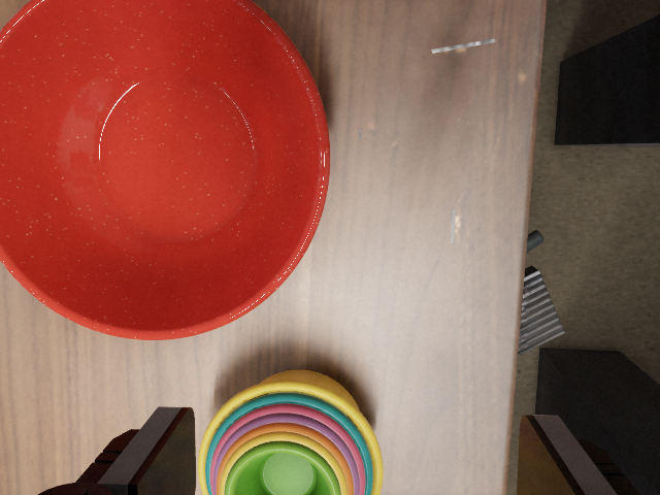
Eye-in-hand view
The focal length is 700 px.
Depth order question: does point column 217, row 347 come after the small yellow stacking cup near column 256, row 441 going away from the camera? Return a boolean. True
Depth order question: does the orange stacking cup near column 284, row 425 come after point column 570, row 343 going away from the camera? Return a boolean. False
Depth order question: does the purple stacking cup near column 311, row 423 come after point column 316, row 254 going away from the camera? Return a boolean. False
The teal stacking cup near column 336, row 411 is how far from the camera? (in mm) I'd say 317 mm.
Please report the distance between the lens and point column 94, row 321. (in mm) Roughly 318 mm from the viewpoint.
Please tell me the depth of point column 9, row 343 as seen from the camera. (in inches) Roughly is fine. Looks like 15 in.
